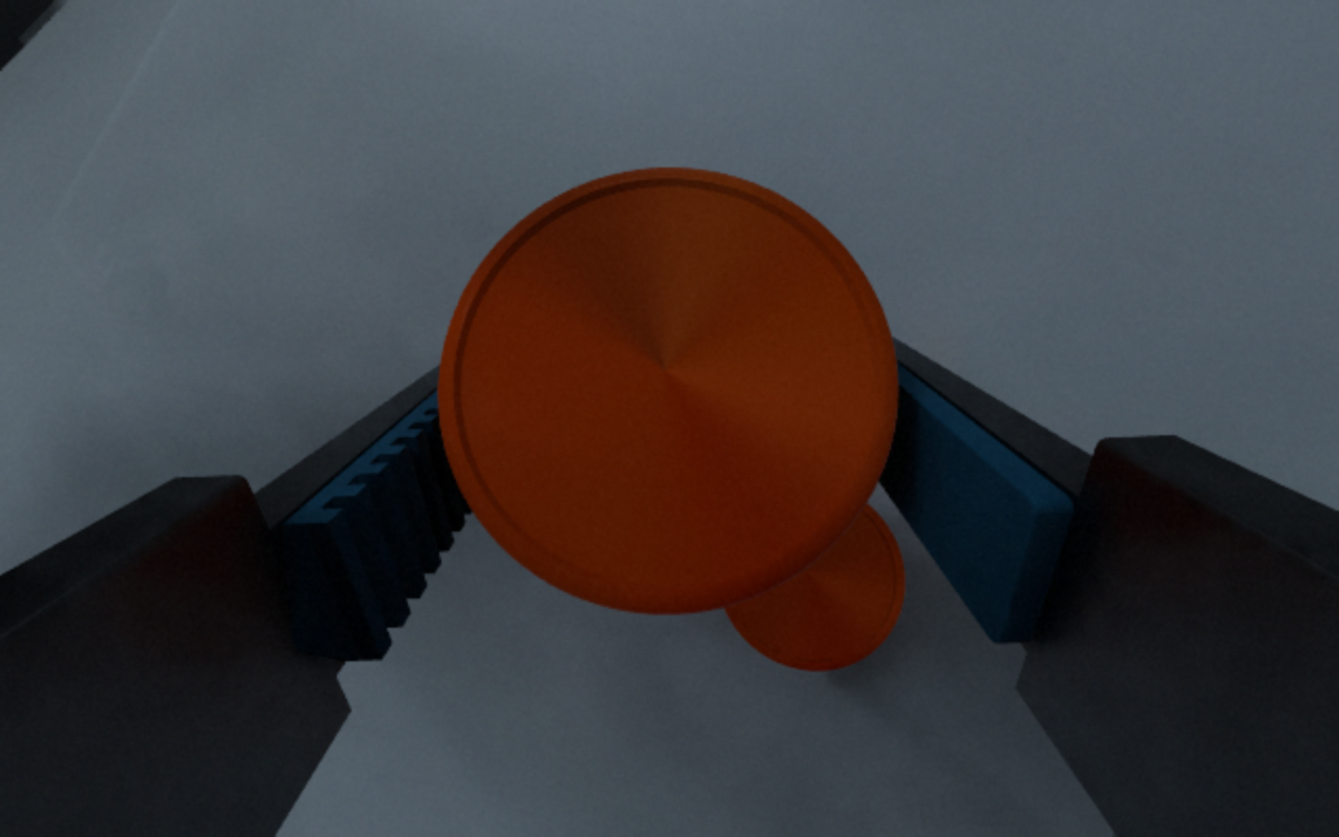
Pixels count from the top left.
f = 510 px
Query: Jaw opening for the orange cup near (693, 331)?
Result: Around 5.2 centimetres
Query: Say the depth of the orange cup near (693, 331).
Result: Around 6.0 centimetres
